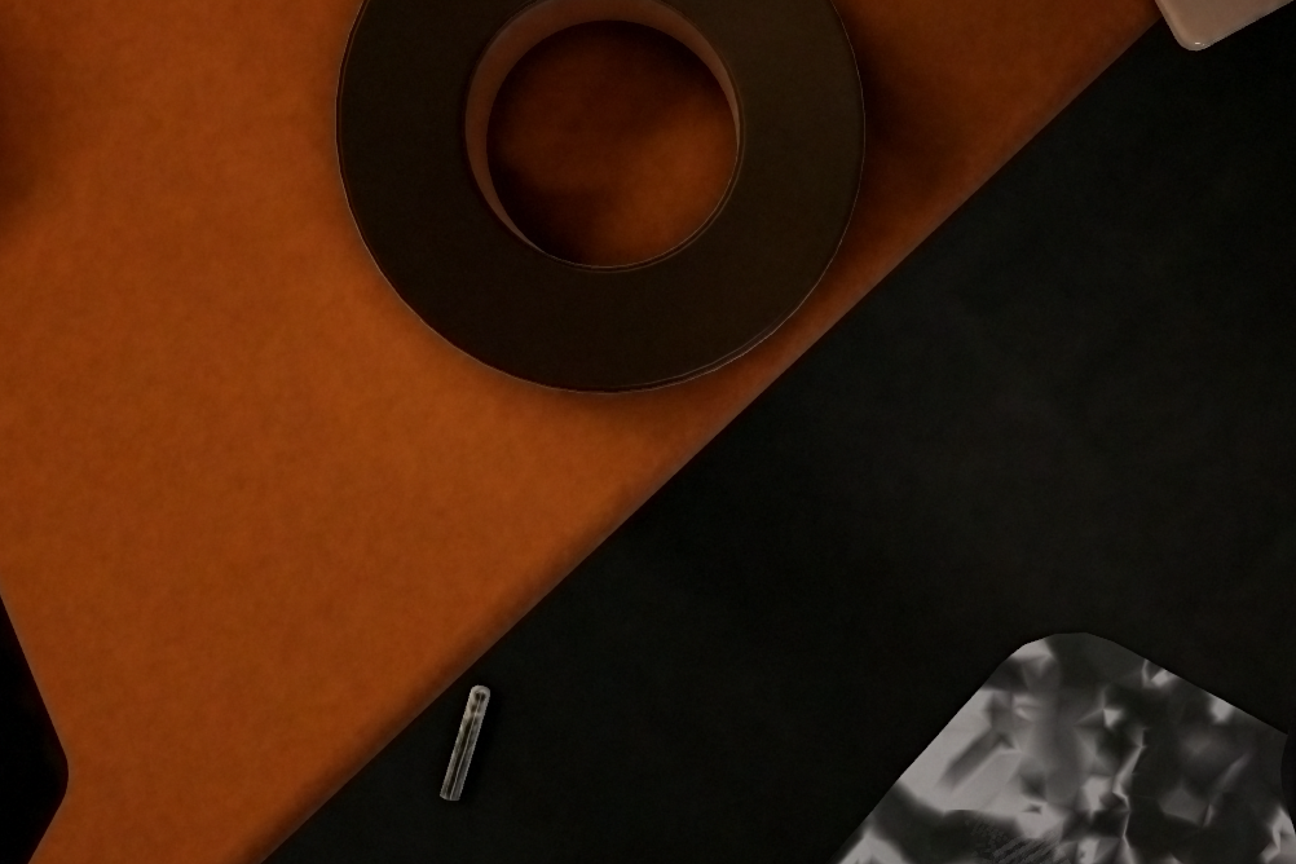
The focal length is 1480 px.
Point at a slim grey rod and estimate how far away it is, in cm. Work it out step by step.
Location: (476, 704)
Edge pixels: (448, 799), (482, 685)
Apparent size = √((482 - 448)² + (799 - 685)²) = 119 px
Real size ≈ 6.1 cm
Distance = focal length × real size / apparent size = 1480 × 6.1 / 119 = 75.9 cm
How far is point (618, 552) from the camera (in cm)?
76.5
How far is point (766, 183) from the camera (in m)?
0.18
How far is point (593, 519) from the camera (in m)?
0.21
